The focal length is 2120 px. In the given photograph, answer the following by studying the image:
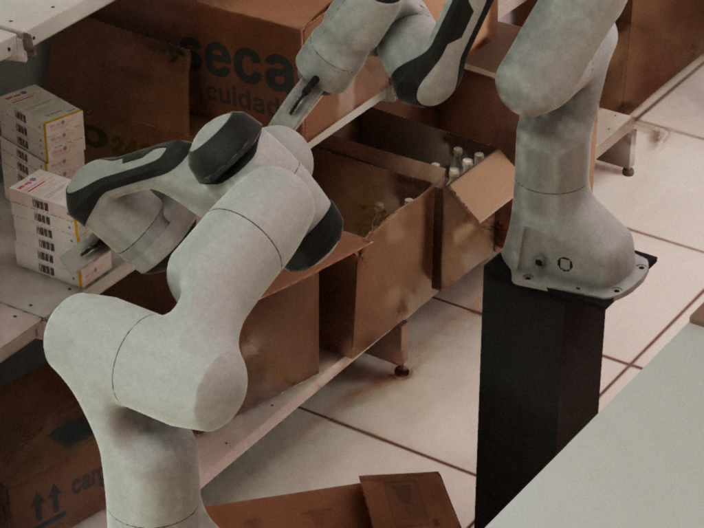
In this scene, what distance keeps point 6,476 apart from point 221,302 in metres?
1.037

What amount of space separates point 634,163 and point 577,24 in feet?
5.850

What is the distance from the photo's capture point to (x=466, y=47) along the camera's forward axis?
2.977 m

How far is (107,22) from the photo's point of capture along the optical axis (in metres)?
3.426

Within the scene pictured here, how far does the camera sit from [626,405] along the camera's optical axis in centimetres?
202.4

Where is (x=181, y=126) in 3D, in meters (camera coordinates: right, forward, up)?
(-0.267, 3.326, 0.216)

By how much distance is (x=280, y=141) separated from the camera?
8.701ft

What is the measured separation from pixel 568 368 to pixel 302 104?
0.600 m

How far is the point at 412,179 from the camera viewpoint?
3.871m

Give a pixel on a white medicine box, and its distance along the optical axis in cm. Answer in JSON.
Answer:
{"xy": [33, 251], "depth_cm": 316.7}

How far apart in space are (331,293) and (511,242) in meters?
0.656

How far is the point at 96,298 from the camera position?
2.381m

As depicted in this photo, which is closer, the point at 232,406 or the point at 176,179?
the point at 232,406

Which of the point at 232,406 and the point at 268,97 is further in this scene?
the point at 268,97

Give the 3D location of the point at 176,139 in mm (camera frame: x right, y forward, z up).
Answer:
(-277, 3342, 197)

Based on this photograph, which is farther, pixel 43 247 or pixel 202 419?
pixel 43 247

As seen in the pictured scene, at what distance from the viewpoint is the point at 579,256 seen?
3111mm

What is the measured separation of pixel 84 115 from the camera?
3430 mm
